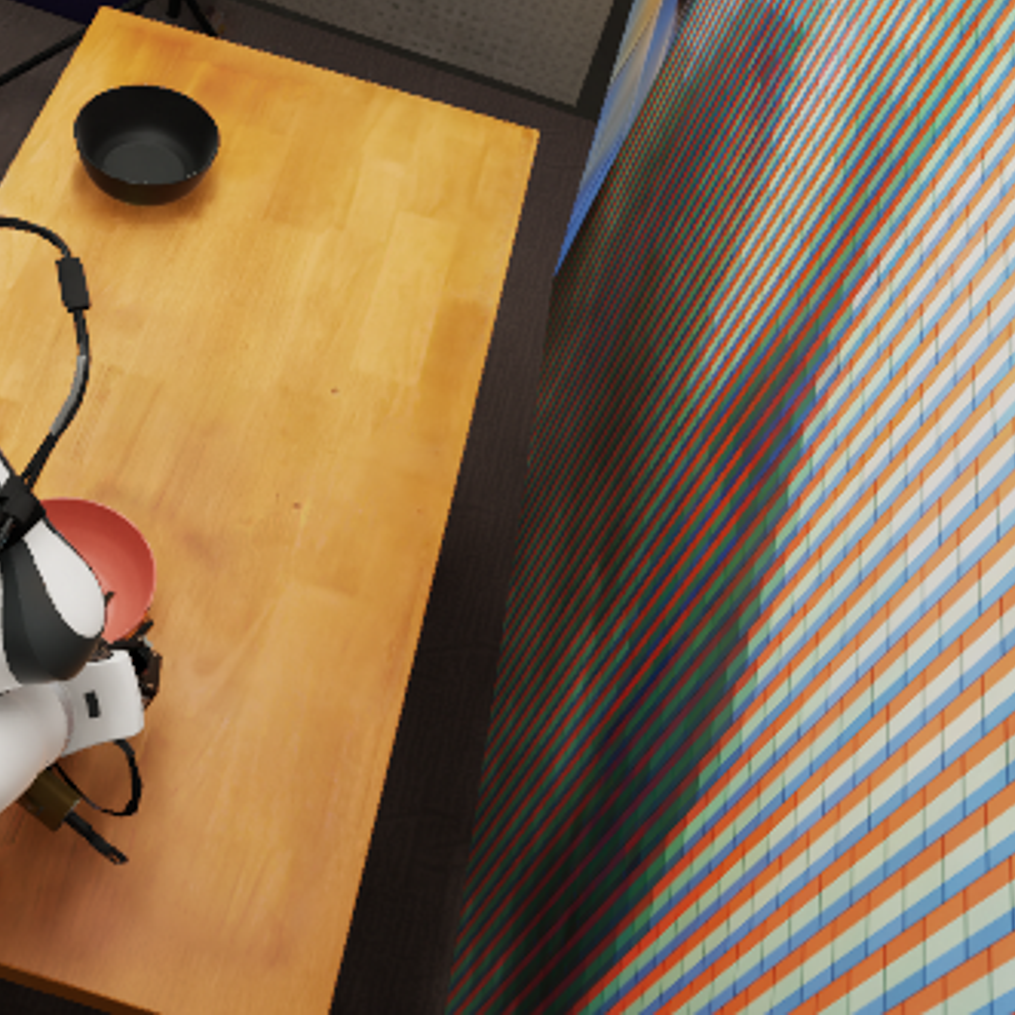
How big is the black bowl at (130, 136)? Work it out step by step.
Real size: about 16.7 cm
Opposite edges: (77, 145), (220, 145)
Size in the image = 220 - 77 = 143 px
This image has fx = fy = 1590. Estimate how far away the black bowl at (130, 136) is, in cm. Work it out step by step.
Distance = focal length * real size / size in the image = 1590 * 16.7 / 143 = 185.7 cm
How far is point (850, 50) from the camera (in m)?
1.554
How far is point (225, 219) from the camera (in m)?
1.851
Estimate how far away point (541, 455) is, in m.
2.536
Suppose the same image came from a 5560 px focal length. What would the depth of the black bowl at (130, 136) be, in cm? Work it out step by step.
Distance = focal length * real size / size in the image = 5560 * 16.7 / 143 = 649.3 cm
